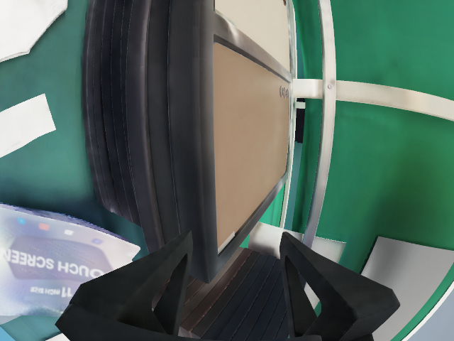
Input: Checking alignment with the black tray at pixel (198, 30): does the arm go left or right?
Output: Left, no doubt.
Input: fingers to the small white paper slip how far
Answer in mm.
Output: 288 mm, roughly.
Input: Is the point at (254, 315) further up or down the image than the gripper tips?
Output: The point at (254, 315) is further down in the image.
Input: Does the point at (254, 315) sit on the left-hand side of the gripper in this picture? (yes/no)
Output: No
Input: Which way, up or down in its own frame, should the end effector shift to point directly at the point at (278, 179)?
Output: Shift down.
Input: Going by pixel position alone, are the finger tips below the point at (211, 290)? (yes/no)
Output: No.
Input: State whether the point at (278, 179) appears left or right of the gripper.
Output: Right, as far as I can tell.
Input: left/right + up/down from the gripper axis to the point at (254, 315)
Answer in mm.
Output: Move 45 mm right and 311 mm down.
